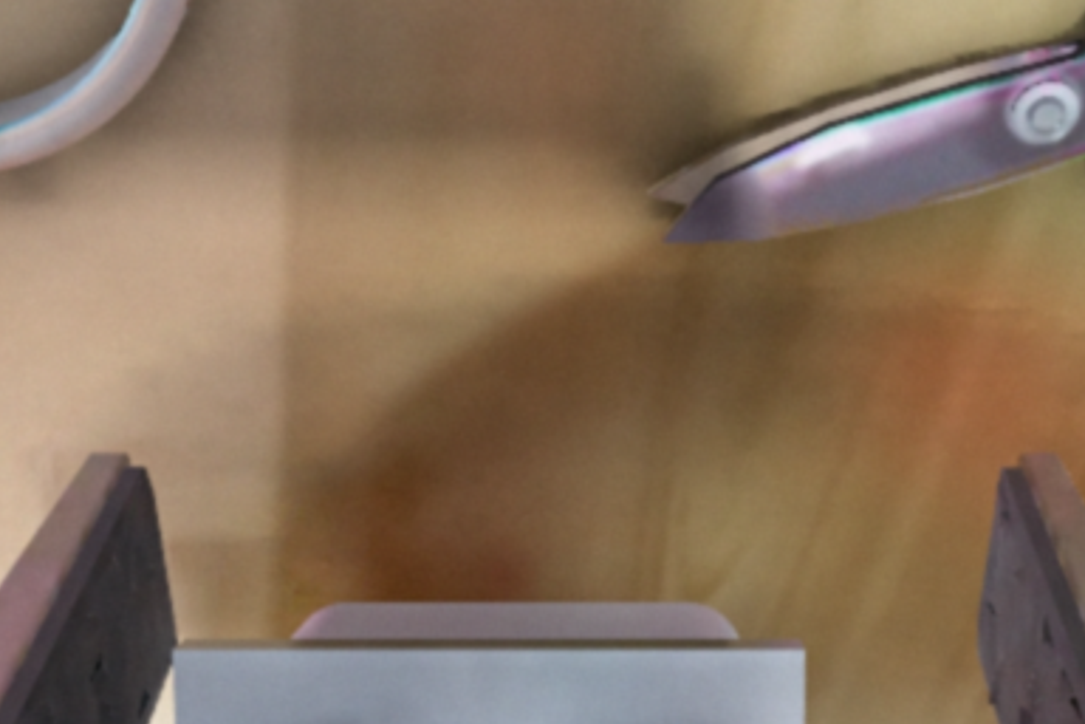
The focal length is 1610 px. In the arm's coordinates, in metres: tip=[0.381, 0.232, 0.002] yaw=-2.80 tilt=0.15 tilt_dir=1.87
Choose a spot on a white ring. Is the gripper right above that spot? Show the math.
White ring: at (29, 139)
Going straight down, the gripper lands at: (595, 159)
Error right in the picture ≈ -0.079 m
Error up in the picture ≈ 0.008 m
Picture right, in the arm's axes = (cos(yaw), sin(yaw)) = (cos(-2.80), sin(-2.80)) = (-0.942, -0.335)
Picture up, in the arm's axes = (-sin(yaw), cos(yaw)) = (0.335, -0.942)
Move = error right × picture right + error up × picture up = -0.079 × (-0.942, -0.335) + 0.008 × (0.335, -0.942) = (0.077, 0.019) m
New position = tip + move = (0.381, 0.232) + (0.077, 0.019) = (0.458, 0.251) m
Length of the move = √(0.077² + 0.019²) = 0.079 m
Lined up (within 0.02 m)? 0.079 ≥ 0.02, so no
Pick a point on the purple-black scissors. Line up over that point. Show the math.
Purple-black scissors: at (778, 176)
Going straight down, the gripper lands at: (595, 159)
Error right in the picture ≈ 0.027 m
Error up in the picture ≈ 0.001 m
Picture right, in the arm's axes = (cos(yaw), sin(yaw)) = (cos(-2.80), sin(-2.80)) = (-0.942, -0.335)
Picture up, in the arm's axes = (-sin(yaw), cos(yaw)) = (0.335, -0.942)
Move = error right × picture right + error up × picture up = 0.027 × (-0.942, -0.335) + 0.001 × (0.335, -0.942) = (-0.025, -0.010) m
New position = tip + move = (0.381, 0.232) + (-0.025, -0.010) = (0.356, 0.222) m
Length of the move = √((-0.025)² + (-0.010)²) = 0.027 m
Lined up before moving (within 0.02 m)? 0.027 ≥ 0.02, so no
